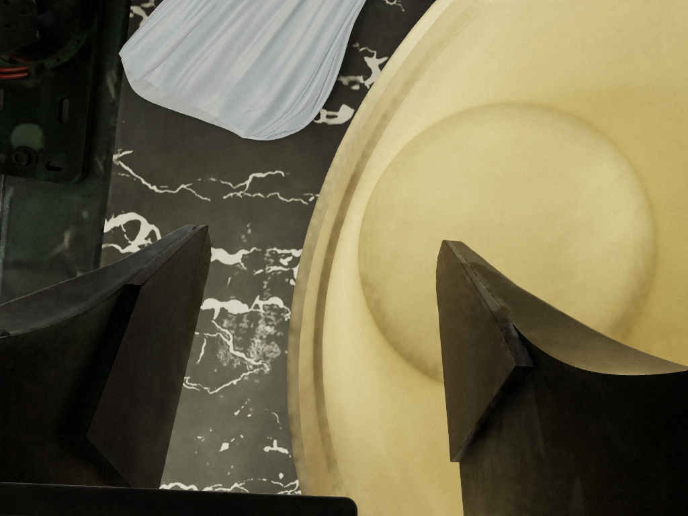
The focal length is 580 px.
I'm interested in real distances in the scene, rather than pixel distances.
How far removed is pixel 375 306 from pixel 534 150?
0.467 feet

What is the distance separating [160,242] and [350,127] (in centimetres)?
4.8

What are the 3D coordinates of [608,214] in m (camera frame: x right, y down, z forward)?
(0.170, -0.028, 0.370)

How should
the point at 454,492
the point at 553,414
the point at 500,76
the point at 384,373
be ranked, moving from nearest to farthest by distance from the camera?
the point at 553,414 < the point at 454,492 < the point at 500,76 < the point at 384,373

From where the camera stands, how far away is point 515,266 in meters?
0.374

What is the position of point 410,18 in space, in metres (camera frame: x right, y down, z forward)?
(0.042, -0.149, 0.357)

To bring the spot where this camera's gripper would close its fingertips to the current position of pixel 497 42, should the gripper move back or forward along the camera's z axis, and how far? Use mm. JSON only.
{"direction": "forward", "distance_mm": 56}

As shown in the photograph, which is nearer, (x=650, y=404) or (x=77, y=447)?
(x=650, y=404)

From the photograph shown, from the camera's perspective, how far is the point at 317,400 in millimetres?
143

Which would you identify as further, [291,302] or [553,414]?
[291,302]

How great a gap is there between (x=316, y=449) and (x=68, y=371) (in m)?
0.072

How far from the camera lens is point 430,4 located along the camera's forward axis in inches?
14.03

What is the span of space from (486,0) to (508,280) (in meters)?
0.066

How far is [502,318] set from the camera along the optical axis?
94 millimetres

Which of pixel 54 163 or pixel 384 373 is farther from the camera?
pixel 54 163

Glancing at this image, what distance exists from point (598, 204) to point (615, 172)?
2.3 cm

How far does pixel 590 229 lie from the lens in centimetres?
37.2

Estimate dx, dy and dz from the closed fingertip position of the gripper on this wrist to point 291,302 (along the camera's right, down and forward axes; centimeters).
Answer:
(-3.1, 3.8, 23.4)

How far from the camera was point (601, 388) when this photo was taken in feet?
0.203

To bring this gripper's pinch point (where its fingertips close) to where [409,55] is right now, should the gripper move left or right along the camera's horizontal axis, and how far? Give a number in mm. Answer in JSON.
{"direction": "right", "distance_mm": 17}

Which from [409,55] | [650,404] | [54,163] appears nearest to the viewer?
[650,404]

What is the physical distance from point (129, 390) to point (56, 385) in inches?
0.78

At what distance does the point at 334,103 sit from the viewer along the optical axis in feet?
1.192

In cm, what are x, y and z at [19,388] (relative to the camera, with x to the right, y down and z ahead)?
(-3.9, 1.6, 7.0)

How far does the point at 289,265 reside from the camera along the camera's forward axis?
0.376 meters

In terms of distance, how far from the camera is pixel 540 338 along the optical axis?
0.086 meters

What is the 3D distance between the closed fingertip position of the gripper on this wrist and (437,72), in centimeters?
5.9
